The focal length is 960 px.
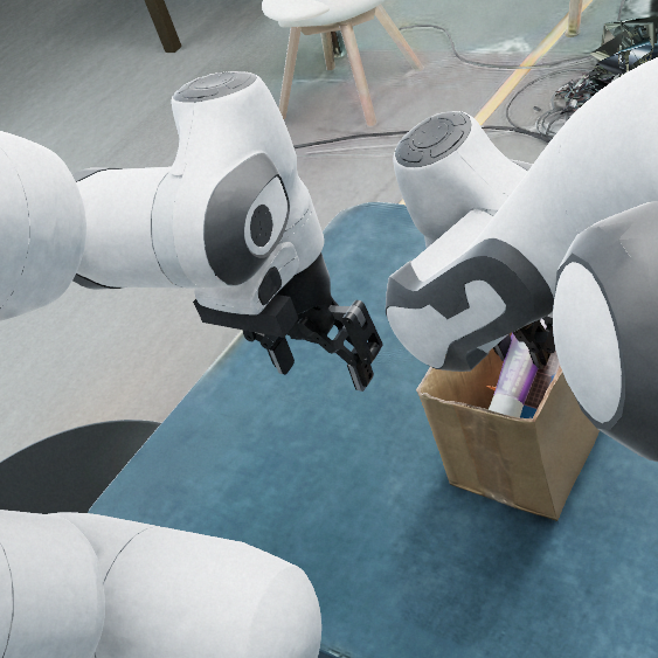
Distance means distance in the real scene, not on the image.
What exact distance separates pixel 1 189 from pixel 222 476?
0.777 metres

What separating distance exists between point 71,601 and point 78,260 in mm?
187

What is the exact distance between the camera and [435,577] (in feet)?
3.356

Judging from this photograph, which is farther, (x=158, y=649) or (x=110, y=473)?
(x=110, y=473)

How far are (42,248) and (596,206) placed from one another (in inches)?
11.39

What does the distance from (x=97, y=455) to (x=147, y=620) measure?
114.8cm

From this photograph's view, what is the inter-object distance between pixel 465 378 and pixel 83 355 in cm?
185.4

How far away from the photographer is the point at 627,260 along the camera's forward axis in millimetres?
366

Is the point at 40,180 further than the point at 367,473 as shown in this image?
No

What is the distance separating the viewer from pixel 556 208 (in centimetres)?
54.1

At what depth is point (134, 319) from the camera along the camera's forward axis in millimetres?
2796

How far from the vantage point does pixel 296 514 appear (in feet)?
3.720

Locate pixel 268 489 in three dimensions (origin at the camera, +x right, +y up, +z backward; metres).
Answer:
(-0.074, -0.195, -1.175)

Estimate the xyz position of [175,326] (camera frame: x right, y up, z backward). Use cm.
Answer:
(-43.5, 0.7, -271.9)

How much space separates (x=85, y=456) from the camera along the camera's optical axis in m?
1.715

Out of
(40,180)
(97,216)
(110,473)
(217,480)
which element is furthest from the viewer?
(110,473)

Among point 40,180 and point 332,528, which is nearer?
point 40,180

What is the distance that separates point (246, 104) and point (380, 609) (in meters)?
0.553

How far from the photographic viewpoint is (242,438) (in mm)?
1250

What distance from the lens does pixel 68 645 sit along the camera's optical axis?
514mm

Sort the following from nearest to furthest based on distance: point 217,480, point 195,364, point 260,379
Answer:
point 217,480 → point 260,379 → point 195,364

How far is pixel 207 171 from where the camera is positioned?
2.334ft

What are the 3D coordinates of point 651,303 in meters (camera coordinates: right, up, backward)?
(0.118, 0.010, -0.357)
